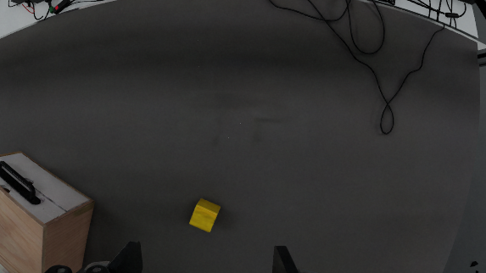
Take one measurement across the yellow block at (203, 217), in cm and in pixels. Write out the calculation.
Actual size ≈ 6.6 cm
Opposite edges: (199, 228), (210, 201)
Size in pixels = √((210 − 199)² + (228 − 201)²) = 29 px
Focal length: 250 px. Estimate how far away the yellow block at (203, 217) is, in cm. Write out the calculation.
Distance from the camera = focal length × actual size ÷ size in pixels = 250 × 6.6 ÷ 29 = 56.9 cm
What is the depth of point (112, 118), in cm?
57.5
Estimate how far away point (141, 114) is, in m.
0.561
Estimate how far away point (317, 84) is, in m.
0.488
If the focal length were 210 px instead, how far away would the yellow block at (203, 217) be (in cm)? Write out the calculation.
Distance from the camera = focal length × actual size ÷ size in pixels = 210 × 6.6 ÷ 29 = 47.8 cm
